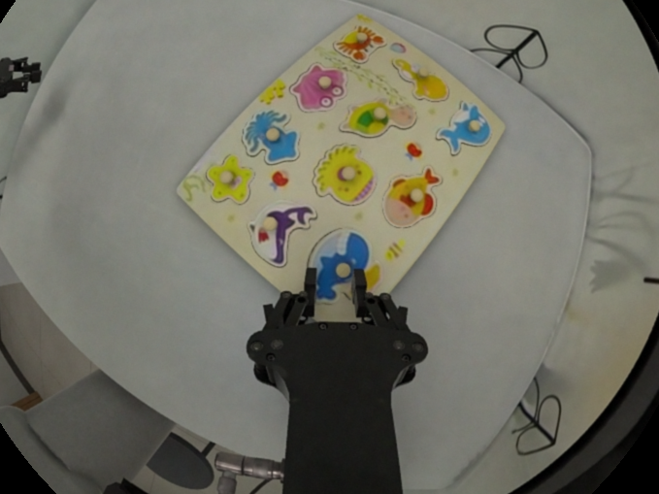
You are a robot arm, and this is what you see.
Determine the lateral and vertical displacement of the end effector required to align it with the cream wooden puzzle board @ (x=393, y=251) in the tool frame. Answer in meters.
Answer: 0.056 m right, 0.015 m down
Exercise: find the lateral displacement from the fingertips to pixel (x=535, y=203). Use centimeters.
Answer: 25.0 cm right
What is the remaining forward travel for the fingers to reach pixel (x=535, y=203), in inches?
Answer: 3.6 in
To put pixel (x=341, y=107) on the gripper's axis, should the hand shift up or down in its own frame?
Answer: up
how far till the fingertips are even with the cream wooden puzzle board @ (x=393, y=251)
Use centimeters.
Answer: 5.6 cm
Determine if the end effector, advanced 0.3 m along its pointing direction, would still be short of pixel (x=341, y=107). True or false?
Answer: false
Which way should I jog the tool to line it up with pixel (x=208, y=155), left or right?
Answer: left
